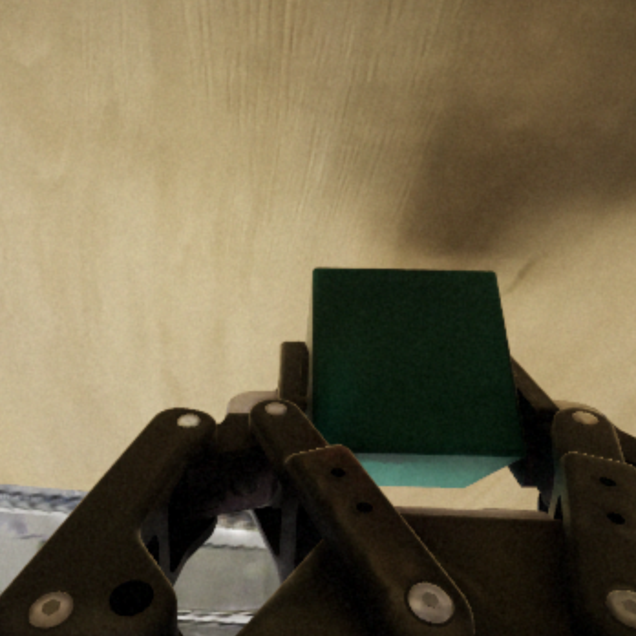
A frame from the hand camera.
Would you say the spot at (508, 445) or the spot at (161, 490) is farther from the camera? Answer in JSON.
=> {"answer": "spot at (508, 445)"}
Distance of the spot at (145, 276) relative to the spot at (161, 490), in mm? Answer in JSON.
=> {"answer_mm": 192}
Depth estimate for the spot at (145, 276), please. (Unit: mm) Answer in JSON.
=> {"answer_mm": 273}
